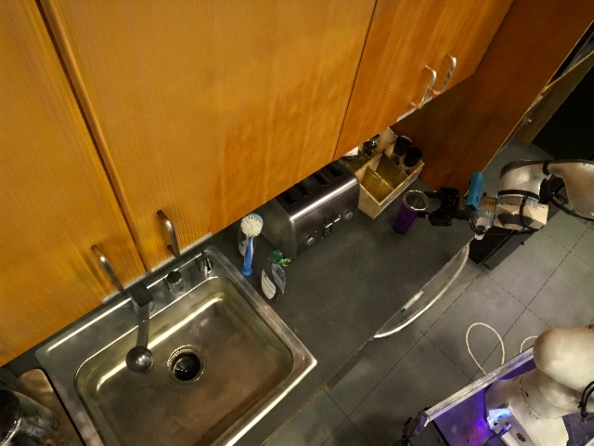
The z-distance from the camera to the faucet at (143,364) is 84.8 cm.
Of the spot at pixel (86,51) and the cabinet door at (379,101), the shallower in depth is the spot at pixel (86,51).
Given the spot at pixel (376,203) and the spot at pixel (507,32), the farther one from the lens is the spot at pixel (376,203).
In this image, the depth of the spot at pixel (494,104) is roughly 117.0 cm.
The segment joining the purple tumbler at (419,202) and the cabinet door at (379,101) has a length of 55.7 cm.
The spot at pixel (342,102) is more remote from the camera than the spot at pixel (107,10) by 39.4 cm.
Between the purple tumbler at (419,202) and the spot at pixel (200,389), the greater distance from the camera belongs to the purple tumbler at (419,202).
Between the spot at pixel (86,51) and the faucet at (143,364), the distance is 68.6 cm.
